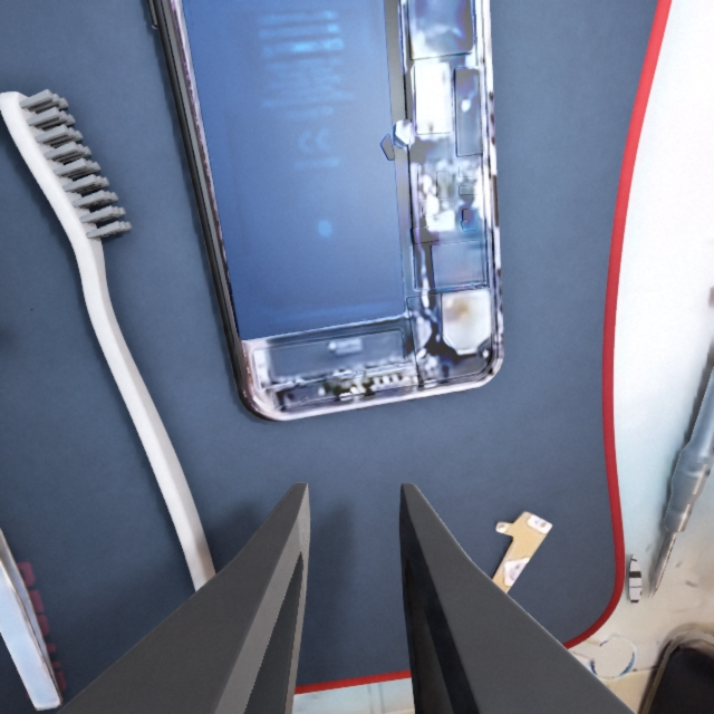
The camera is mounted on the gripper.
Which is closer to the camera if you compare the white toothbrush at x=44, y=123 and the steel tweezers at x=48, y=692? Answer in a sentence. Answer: The nearer one is the white toothbrush.
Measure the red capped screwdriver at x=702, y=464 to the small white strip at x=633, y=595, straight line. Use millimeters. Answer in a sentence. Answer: I'd say 60 mm.
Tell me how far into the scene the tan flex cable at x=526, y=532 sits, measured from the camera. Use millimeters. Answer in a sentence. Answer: I'd estimate 160 mm.
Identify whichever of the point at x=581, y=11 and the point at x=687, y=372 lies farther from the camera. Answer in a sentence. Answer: The point at x=687, y=372 is the farther one.
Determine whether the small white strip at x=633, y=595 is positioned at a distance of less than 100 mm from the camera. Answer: no
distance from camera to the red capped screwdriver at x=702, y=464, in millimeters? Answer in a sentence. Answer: I'd say 155 mm.
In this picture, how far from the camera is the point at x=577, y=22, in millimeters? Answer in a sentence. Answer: It's 121 mm away.
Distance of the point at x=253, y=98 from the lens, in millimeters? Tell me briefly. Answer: Estimated at 112 mm.
